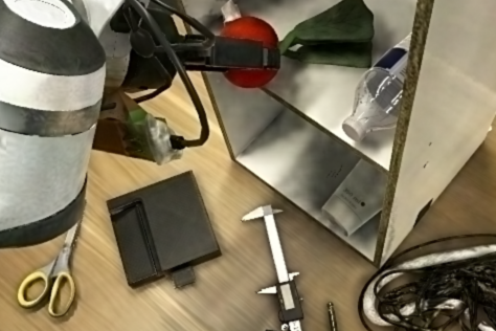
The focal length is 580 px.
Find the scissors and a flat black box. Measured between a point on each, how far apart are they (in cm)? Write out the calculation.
Scissors: pixel (60, 264), depth ≈ 91.1 cm
Flat black box: pixel (185, 236), depth ≈ 90.4 cm
Offset in the image plane ≈ 20.3 cm
Depth offset = 91.1 − 90.4 = 0.7 cm
Distance = √(offset in the image plane² + depth offset²) = √(20.3² + 0.7²) = 20.3 cm
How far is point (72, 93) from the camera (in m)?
0.39
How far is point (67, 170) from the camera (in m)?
0.42
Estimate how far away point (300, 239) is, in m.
0.92
